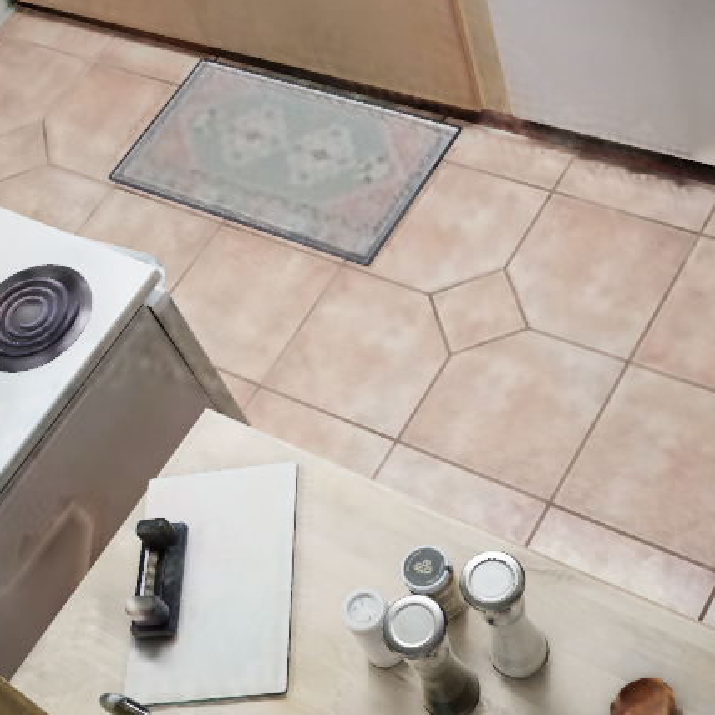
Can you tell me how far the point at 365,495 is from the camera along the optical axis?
5.058 ft

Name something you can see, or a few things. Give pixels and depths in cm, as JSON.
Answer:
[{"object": "tall dark pepper grinder", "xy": [443, 687], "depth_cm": 130.2}, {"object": "white cutting board", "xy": [244, 548], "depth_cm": 153.3}, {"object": "tall salt grinder", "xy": [530, 649], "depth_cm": 132.9}, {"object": "wooden spoon", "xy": [635, 707], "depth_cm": 130.6}]

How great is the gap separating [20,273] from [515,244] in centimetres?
132.6

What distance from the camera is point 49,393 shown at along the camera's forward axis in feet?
5.748

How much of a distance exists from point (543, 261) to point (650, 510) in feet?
2.202

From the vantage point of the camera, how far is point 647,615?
1.367m

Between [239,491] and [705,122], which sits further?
[705,122]

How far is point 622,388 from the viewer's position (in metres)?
2.609

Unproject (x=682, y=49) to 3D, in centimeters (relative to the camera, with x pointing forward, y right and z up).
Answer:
(250.0, 63.8, 60.4)

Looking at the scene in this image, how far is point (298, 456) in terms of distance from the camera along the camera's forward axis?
62.91 inches

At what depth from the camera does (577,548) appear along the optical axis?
2.431m

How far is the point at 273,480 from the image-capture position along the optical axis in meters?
1.578

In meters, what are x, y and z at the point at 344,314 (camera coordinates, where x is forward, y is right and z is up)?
(2.900, -0.028, 0.097)

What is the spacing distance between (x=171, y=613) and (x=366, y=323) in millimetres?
1457

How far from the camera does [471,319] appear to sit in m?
2.803

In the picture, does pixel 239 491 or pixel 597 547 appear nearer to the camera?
pixel 239 491

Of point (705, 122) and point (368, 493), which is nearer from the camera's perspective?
point (368, 493)

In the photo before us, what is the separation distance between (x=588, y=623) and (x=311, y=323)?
1618mm
